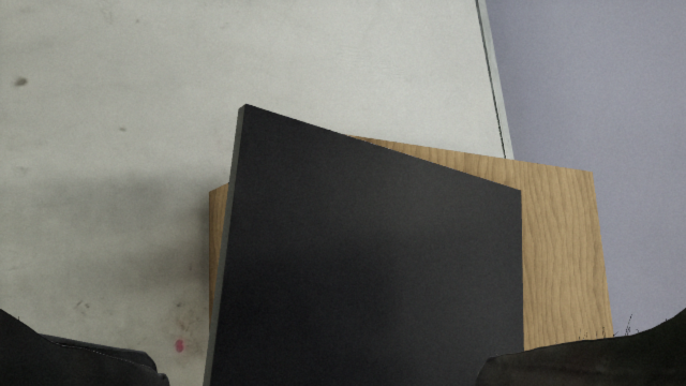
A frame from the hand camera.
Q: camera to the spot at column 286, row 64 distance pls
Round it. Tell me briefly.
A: I'd estimate 29 centimeters.
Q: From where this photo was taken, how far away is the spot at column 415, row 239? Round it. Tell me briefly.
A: I'd estimate 17 centimeters.
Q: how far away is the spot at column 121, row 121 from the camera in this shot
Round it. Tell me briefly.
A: 24 centimeters, roughly.
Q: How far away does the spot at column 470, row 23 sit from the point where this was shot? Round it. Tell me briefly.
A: Approximately 40 centimeters.
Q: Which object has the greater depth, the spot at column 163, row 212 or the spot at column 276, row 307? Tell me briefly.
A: The spot at column 163, row 212, I'd say.
